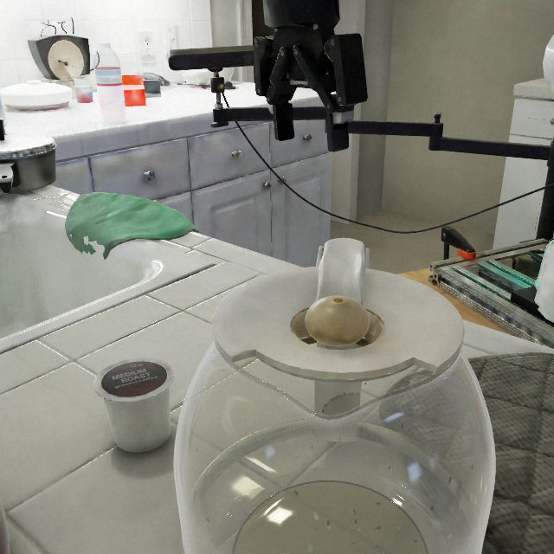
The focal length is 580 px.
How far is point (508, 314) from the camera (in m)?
0.854
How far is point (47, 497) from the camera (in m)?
0.335
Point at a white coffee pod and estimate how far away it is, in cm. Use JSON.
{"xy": [138, 409], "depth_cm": 35.3}
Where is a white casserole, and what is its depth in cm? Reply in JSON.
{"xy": [20, 101], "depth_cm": 161.2}
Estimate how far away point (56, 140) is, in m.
1.293
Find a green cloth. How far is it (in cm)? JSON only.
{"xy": [95, 214], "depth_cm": 77.7}
